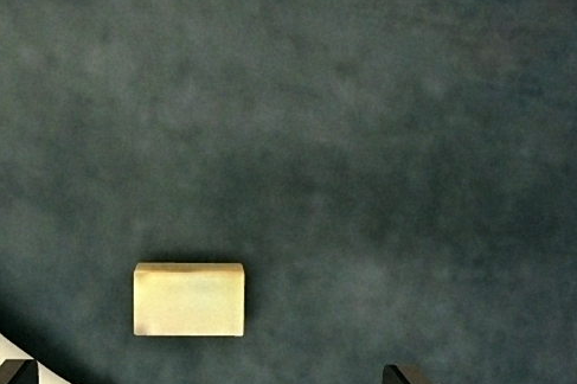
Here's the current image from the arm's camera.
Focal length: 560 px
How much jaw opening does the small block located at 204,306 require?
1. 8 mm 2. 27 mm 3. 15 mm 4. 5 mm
2
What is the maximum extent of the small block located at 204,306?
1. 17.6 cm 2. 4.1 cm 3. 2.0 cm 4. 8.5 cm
2
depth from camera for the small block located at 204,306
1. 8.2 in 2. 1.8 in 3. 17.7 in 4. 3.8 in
1
